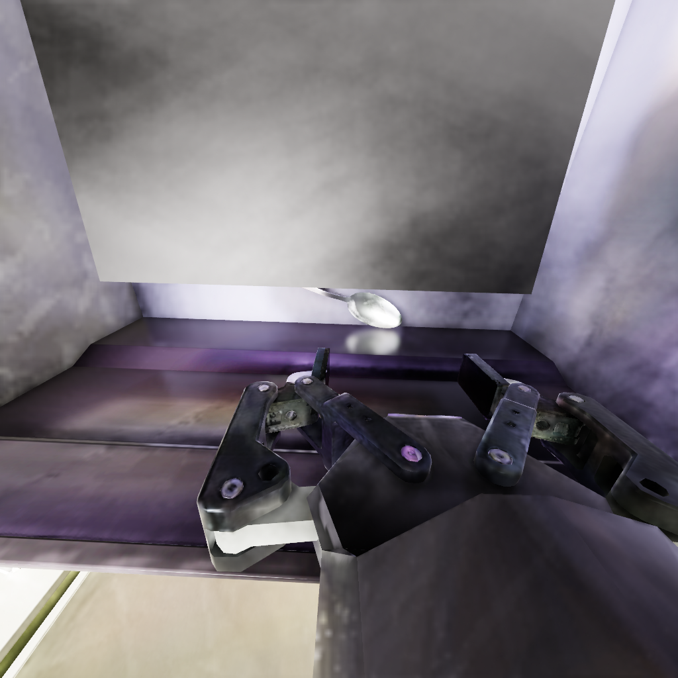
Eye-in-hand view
- depth reading for the spoon located at <385, 318>: 0.279 m.
- pixel <347, 28> camera depth: 0.126 m.
- estimated depth of pixel <358, 496>: 0.068 m.
- sensor-to-pixel <676, 365> distance: 0.143 m.
- pixel <276, 653> depth estimate: 0.269 m.
